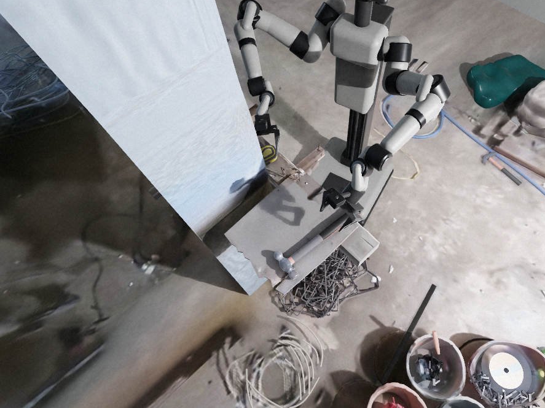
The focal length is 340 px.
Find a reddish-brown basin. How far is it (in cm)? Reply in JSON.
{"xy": [474, 372], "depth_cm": 174.6}
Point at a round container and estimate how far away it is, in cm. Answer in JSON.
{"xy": [426, 372], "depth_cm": 170.8}
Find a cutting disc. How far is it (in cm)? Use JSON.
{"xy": [519, 381], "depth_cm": 168.3}
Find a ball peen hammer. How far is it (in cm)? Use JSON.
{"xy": [284, 266], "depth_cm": 107.3}
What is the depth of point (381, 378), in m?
1.808
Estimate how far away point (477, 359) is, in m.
1.767
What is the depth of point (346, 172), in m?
2.173
